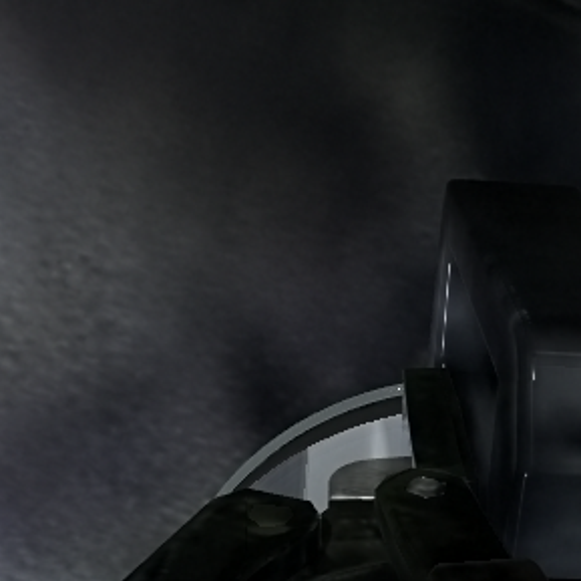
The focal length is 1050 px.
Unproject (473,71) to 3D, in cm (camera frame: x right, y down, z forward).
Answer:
(4.3, -5.2, 24.5)

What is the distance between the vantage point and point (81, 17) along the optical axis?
0.798 ft

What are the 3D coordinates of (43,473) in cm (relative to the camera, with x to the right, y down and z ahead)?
(-6.6, 4.9, 29.0)

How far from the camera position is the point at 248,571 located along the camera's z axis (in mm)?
109

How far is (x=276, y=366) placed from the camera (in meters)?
0.275

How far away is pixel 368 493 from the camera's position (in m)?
0.132

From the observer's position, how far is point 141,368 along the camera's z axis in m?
0.277

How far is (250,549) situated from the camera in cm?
11.2

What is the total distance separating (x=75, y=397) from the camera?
0.281 metres

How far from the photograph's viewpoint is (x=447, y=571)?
100 millimetres

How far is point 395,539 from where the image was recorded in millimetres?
114
